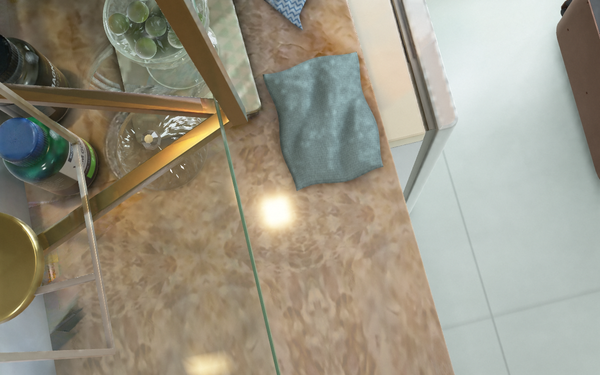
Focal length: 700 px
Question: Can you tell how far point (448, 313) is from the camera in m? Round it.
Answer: 1.6

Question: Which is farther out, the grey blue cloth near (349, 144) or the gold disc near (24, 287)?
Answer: grey blue cloth

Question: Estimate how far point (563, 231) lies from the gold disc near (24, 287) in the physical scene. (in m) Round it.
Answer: 1.4

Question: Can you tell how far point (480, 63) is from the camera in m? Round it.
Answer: 1.7

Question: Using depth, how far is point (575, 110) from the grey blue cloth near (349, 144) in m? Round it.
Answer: 1.1

